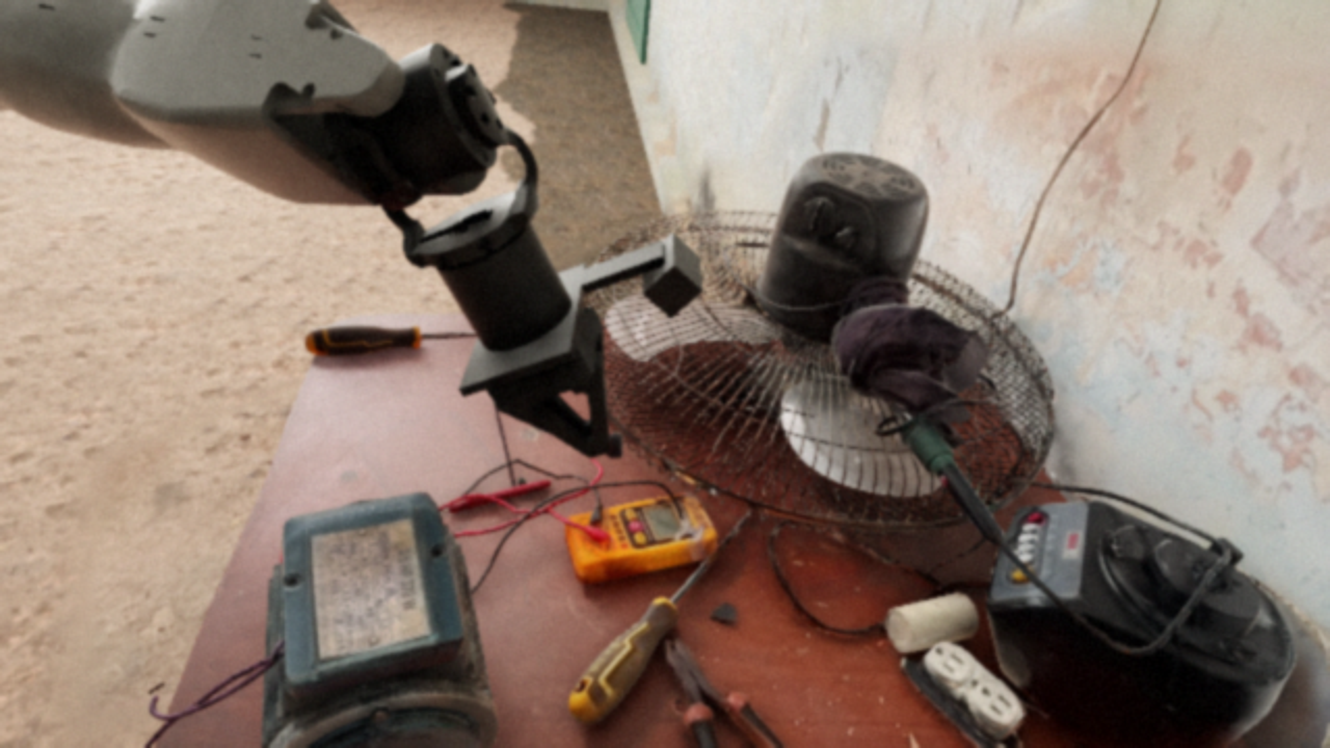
**Question:** What's the real length of the dark purple cloth at (x=909, y=379), longest dimension (centimetres)?
**Answer:** 11.4

**Question:** Please check if the dark purple cloth at (x=909, y=379)'s width goes beyond 10 centimetres.
**Answer:** no

**Question:** how big is the orange multimeter lengthwise
Use centimetres.
**Answer:** 11.0

**Question:** Does a 10 centimetres opening suffice to grasp the orange multimeter across its width?
**Answer:** yes

